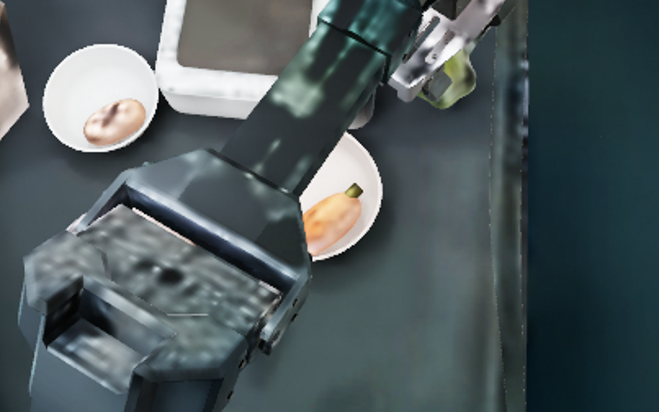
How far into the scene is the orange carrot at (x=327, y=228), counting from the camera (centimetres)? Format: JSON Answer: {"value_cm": 71.9}
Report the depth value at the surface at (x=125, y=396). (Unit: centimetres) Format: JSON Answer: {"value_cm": 34.6}
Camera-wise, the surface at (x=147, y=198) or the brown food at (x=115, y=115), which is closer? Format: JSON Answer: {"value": "surface at (x=147, y=198)"}
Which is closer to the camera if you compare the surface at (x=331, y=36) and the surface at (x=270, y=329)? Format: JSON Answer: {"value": "surface at (x=270, y=329)"}
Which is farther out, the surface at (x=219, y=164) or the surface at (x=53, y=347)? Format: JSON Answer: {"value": "surface at (x=219, y=164)"}
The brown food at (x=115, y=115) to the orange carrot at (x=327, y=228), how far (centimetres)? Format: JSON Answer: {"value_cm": 20.9}
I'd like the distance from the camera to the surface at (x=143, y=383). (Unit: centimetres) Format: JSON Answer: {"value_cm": 34.5}
